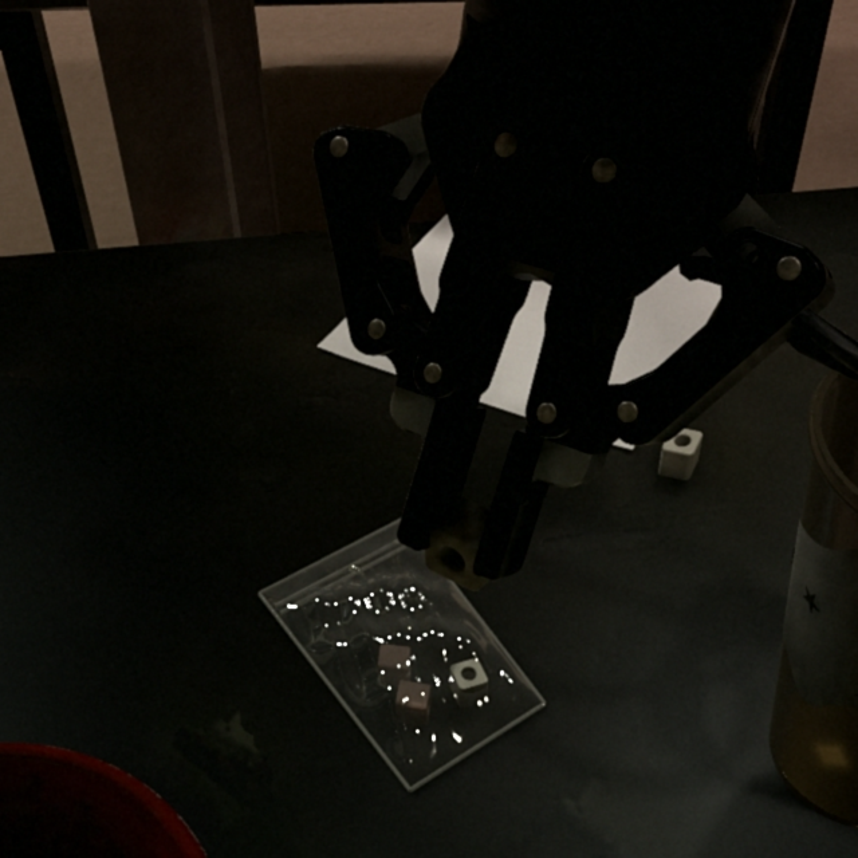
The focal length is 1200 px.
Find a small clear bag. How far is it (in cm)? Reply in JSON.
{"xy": [456, 699], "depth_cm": 44.6}
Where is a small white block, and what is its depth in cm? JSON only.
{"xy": [688, 451], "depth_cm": 53.4}
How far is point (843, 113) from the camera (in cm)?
172.0
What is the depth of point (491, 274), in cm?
28.8
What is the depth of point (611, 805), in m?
0.426
